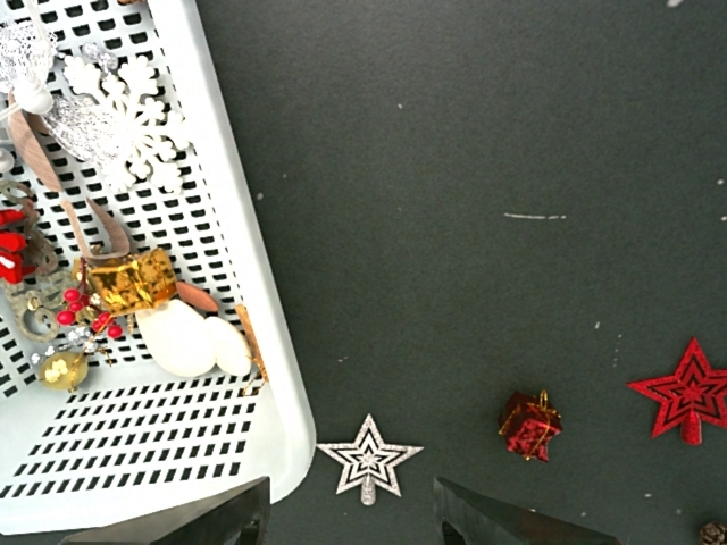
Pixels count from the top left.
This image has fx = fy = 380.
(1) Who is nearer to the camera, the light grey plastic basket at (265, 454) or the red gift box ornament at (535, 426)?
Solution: the light grey plastic basket
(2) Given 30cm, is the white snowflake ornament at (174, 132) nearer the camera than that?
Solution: yep
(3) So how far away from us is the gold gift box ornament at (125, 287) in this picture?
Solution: 24.2cm
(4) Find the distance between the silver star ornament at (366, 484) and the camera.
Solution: 33.9cm
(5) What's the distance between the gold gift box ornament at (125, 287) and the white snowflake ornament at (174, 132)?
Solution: 10.3cm
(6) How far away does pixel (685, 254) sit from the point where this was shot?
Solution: 26.1cm
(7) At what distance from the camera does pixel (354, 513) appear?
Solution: 37.0cm
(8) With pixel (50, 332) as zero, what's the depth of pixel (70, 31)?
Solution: -6.6cm
